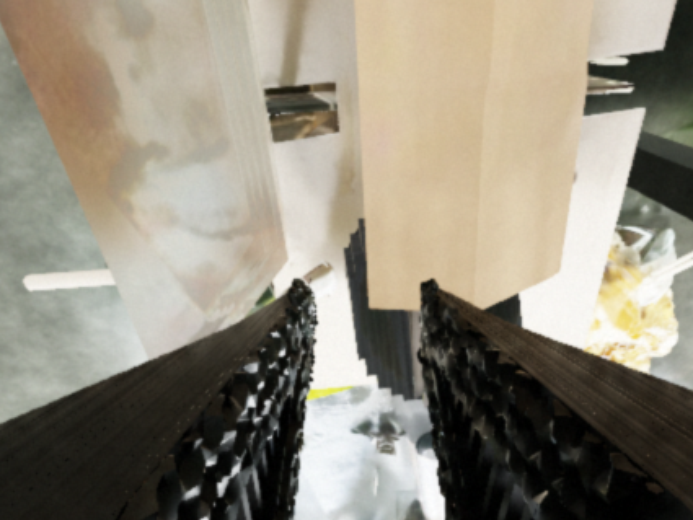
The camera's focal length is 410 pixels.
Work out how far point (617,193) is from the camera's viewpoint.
9.2 inches

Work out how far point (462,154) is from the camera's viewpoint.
5.1 inches

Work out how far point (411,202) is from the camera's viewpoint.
5.7 inches

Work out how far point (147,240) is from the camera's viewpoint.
7.4 inches

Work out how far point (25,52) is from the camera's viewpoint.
5.8 inches

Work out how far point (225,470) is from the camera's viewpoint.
1.6 inches

